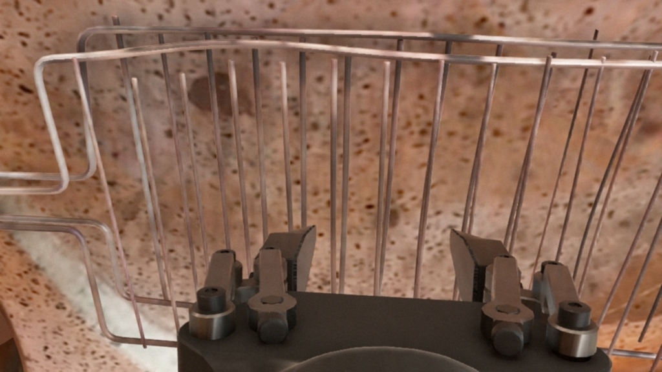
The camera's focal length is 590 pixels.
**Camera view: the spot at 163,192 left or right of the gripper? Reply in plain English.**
For alignment with the spot at 163,192, the direction of travel is left.

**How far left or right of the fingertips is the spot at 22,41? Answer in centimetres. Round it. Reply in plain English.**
In the left-right direction, the spot at 22,41 is displaced from the claw by 16 centimeters left.

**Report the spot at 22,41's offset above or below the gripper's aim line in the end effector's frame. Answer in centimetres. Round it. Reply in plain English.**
In the wrist camera image, the vertical offset of the spot at 22,41 from the gripper's pointing line is 8 centimeters up.

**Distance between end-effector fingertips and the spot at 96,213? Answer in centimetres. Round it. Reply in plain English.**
The Euclidean distance from the gripper fingertips to the spot at 96,213 is 18 centimeters.

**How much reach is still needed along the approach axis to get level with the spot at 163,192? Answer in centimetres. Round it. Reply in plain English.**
The gripper's remaining advance to be level with the spot at 163,192 is 7 centimeters.

